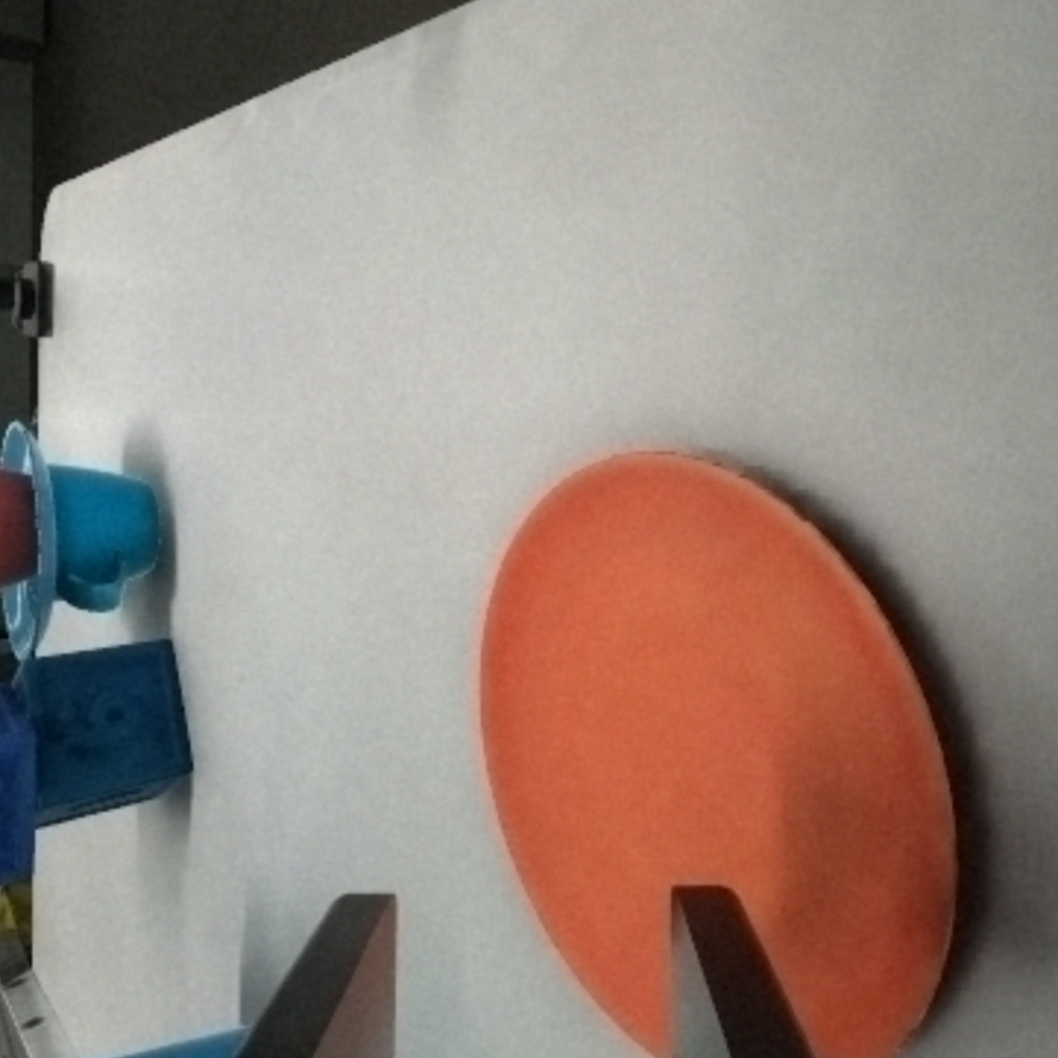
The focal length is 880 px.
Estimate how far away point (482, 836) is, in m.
0.195
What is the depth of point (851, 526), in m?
0.125
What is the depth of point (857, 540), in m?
0.124
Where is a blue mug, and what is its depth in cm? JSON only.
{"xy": [98, 514], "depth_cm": 35.3}
